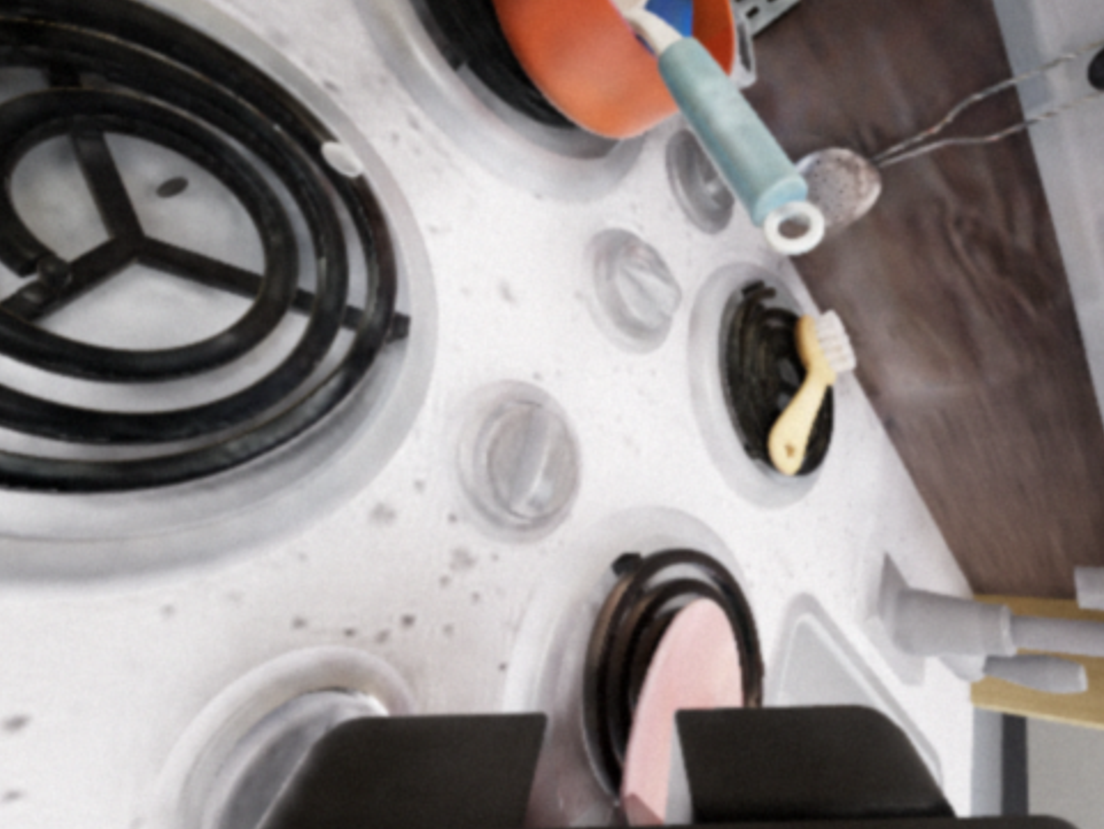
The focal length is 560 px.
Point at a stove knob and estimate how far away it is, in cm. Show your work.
Position in the image: (533, 453)
Endpoints: (525, 404), (525, 523)
Size in the image = 523 - 404 = 119 px
True size: about 3.7 cm
Distance from the camera = focal length * true size / size in the image = 560 * 3.7 / 119 = 17.4 cm
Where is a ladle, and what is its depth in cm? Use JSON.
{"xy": [744, 150], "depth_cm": 12.5}
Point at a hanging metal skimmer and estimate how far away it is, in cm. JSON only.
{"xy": [859, 196], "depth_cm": 30.7}
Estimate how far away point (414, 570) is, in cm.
15.6
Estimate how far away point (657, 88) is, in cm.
17.9
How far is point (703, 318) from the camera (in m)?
0.267
